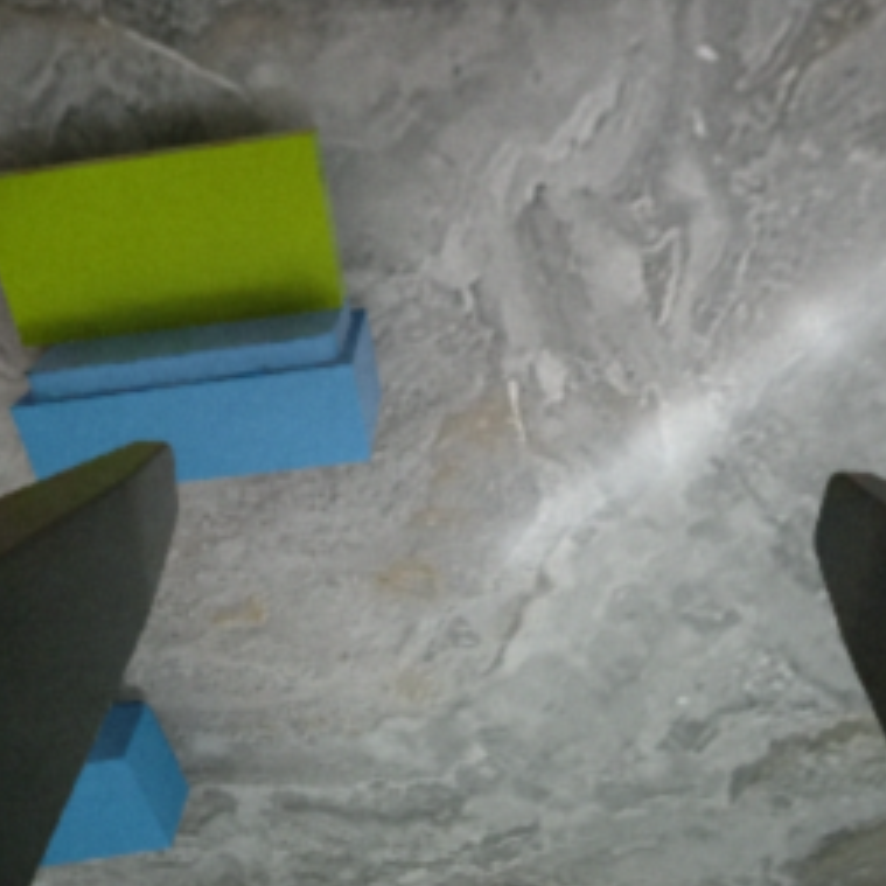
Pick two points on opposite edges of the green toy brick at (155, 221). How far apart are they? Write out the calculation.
Real size ~ 3.2 cm
Endpoints: (145, 150), (170, 328)
Size in pixels = sqrt((170 - 145)**2 + (328 - 150)**2) = 180 px
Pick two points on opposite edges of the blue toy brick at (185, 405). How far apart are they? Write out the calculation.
Real size ~ 6.7 cm
Endpoints: (17, 432), (377, 376)
Size in pixels = sqrt((377 - 17)**2 + (432 - 376)**2) = 364 px
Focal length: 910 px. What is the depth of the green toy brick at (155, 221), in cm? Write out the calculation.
Distance from the camera = focal length * real size / size in pixels = 910 * 3.2 / 180 = 16.2 cm
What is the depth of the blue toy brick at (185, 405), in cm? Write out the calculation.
Distance from the camera = focal length * real size / size in pixels = 910 * 6.7 / 364 = 16.8 cm
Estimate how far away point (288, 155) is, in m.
0.160
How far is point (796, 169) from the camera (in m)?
0.170
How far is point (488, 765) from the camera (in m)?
0.245
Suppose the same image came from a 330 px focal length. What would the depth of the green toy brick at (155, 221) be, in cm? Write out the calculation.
Distance from the camera = focal length * real size / size in pixels = 330 * 3.2 / 180 = 5.9 cm
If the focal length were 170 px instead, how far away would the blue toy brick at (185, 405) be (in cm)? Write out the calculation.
Distance from the camera = focal length * real size / size in pixels = 170 * 6.7 / 364 = 3.1 cm
